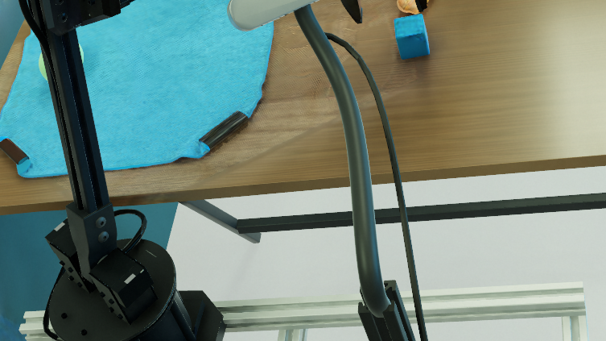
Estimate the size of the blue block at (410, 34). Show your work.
Real span ~ 4.0 cm
Edges: (407, 16), (415, 57)
Span in the image = sqrt((415 - 407)**2 + (57 - 16)**2) = 42 px
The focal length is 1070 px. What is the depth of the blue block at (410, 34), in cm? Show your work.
Depth = focal length * real span / span in the image = 1070 * 4.0 / 42 = 101.9 cm
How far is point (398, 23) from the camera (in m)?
1.04
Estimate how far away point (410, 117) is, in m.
0.99
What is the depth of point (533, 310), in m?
0.88
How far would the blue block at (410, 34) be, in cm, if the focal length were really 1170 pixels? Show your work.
Depth = focal length * real span / span in the image = 1170 * 4.0 / 42 = 111.4 cm
